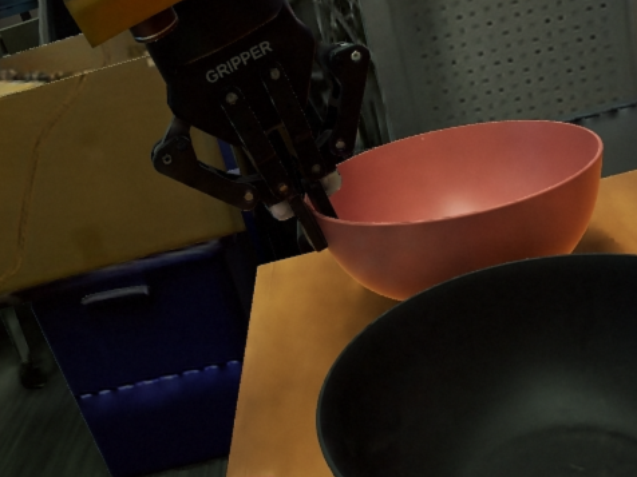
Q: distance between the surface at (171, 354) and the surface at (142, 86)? 0.53 m
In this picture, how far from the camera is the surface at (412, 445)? 0.33 m
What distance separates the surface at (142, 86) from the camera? 1.26 m
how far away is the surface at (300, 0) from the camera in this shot 1.79 m
